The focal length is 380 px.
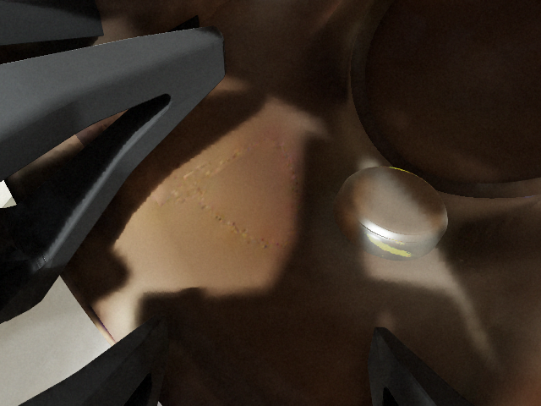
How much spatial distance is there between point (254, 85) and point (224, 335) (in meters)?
0.087

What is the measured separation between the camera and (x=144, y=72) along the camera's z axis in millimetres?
66

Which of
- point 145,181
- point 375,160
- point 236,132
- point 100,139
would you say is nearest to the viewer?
point 100,139

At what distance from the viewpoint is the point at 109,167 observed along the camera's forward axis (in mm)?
84

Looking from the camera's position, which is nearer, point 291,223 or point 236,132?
point 236,132

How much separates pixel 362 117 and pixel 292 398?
0.451ft

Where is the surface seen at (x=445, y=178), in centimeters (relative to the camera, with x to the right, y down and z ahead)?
(8.8, -1.2, 19.3)

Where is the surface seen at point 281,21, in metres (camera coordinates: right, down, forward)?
(0.003, -0.055, 0.117)

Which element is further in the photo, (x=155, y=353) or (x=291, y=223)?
(x=291, y=223)

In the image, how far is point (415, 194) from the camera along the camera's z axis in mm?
161

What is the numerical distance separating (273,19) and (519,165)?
0.422 ft

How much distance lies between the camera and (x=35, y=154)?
0.198 ft

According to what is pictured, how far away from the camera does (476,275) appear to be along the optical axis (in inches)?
5.81

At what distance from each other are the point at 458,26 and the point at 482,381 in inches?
5.21

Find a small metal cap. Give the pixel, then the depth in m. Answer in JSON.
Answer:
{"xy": [375, 198], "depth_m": 0.156}

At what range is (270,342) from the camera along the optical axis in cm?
13.5

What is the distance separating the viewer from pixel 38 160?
9.8 centimetres

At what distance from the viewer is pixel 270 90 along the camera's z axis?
5.68 inches
